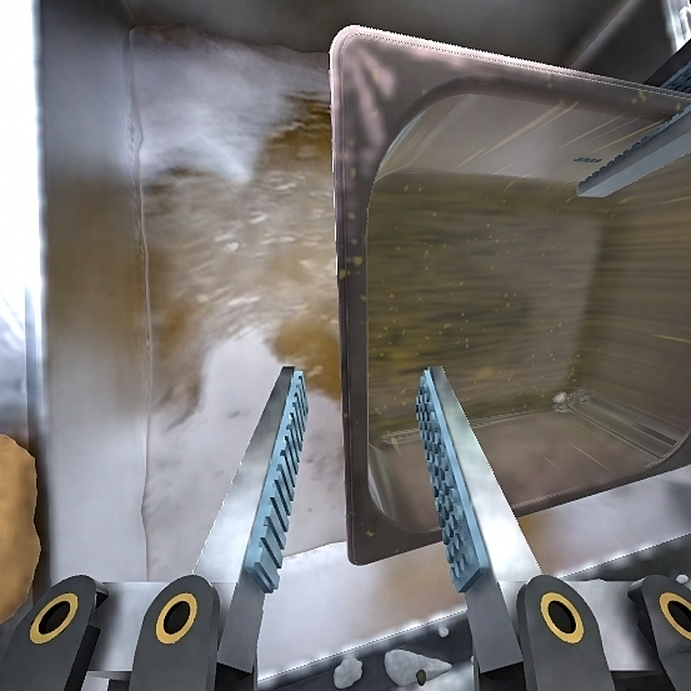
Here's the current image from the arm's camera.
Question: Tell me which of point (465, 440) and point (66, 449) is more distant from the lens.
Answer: Point (66, 449)

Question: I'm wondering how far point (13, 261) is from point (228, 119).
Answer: Roughly 23.3 cm

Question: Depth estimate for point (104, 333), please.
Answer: Roughly 19.3 cm

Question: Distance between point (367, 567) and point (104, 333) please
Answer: Roughly 25.7 cm

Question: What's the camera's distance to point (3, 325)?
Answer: Roughly 14.4 cm

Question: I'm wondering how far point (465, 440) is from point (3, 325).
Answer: Roughly 21.7 cm

